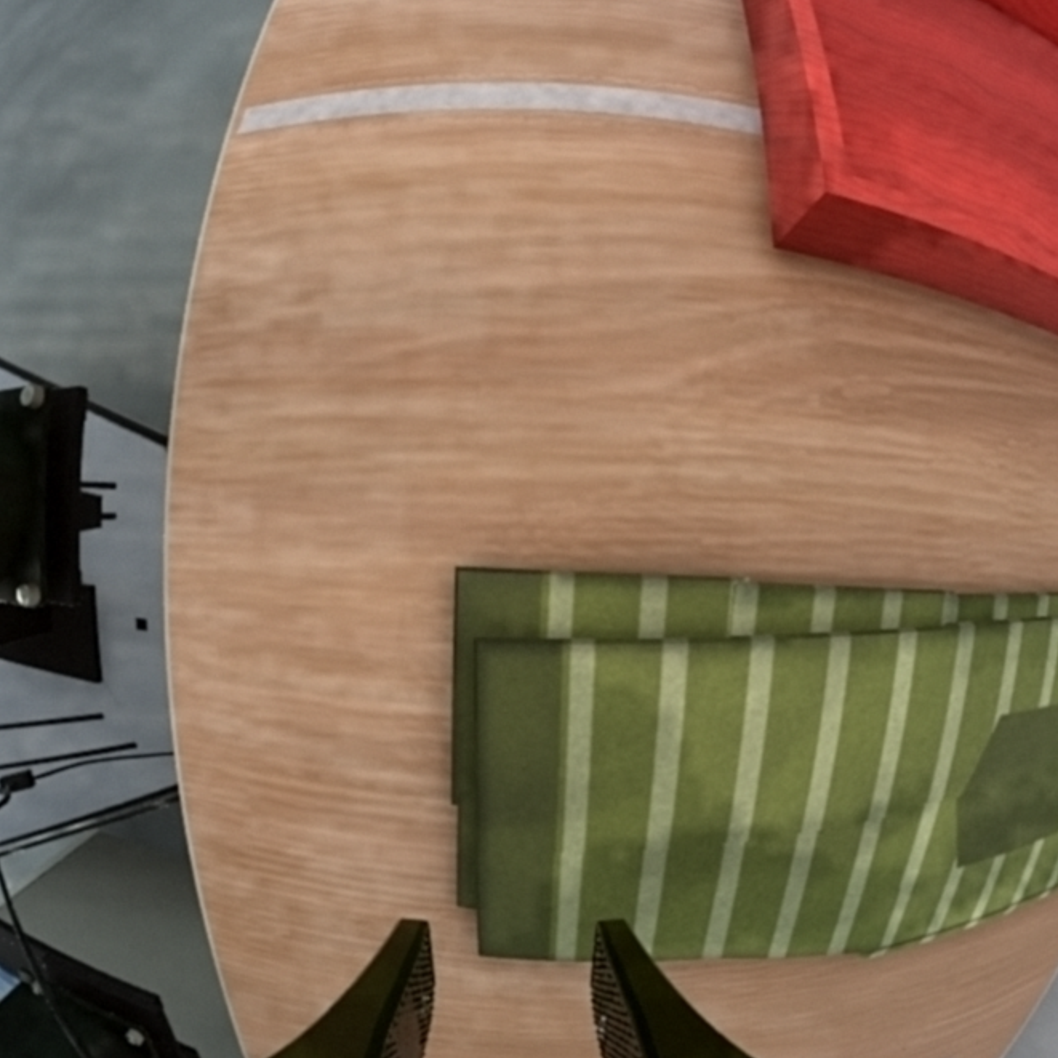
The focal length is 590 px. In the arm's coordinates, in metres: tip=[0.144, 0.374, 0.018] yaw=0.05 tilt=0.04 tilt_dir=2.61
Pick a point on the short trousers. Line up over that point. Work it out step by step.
Short trousers: pixel (700, 754)
Going straight down, the gripper lands at: (520, 817)
Gap right in the image ≈ 0.053 m
Gap up in the image ≈ 0.019 m
Image right, in the arm's axes = (cos(yaw), sin(yaw)) = (cos(0.05), sin(0.05)) = (0.999, 0.050)
Image up, in the arm's axes = (-sin(yaw), cos(yaw)) = (-0.050, 0.999)
Move = gap right * image right + gap up * image up = 0.053 * (0.999, 0.050) + 0.019 * (-0.050, 0.999) = (0.052, 0.022) m
Target = tip + move = (0.144, 0.374) + (0.052, 0.022) = (0.196, 0.396) m
Length of the move = sqrt(0.052^2 + 0.022^2) = 0.056 m
Lined up to begin with (within 0.02 m)? 0.056 >= 0.02, so no
